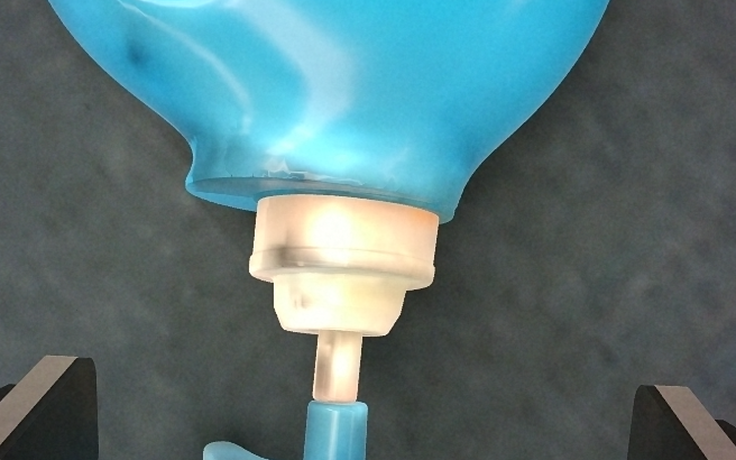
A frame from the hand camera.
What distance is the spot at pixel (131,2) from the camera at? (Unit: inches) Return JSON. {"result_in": 6.4}
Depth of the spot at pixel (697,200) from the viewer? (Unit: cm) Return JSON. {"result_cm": 22.7}
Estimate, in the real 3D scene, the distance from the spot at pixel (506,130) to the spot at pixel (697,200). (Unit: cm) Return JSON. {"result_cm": 7.0}
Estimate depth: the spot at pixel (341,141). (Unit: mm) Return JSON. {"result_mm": 163}
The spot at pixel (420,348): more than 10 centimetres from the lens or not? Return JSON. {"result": true}
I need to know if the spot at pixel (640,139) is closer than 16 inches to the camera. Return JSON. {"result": true}
